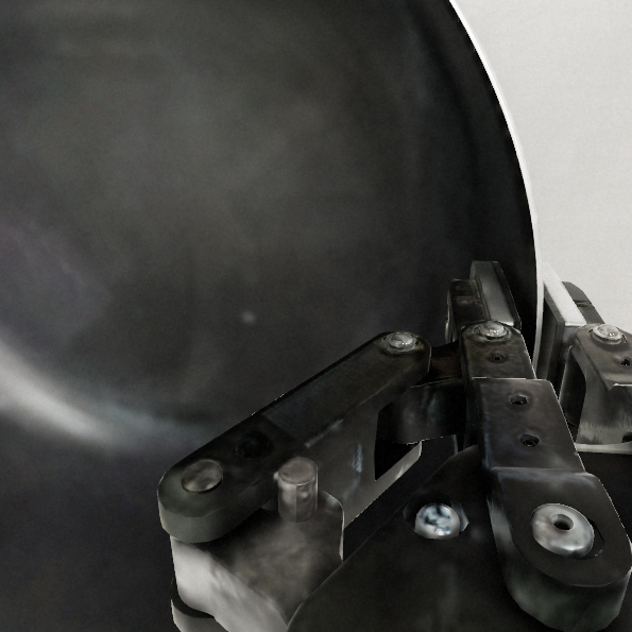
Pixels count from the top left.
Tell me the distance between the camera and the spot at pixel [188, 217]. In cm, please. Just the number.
23.9
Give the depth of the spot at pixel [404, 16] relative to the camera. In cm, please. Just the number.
18.2
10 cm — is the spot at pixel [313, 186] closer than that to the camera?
no
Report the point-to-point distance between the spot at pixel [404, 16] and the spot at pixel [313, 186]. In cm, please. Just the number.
6.8
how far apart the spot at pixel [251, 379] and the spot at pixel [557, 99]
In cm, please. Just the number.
16.6
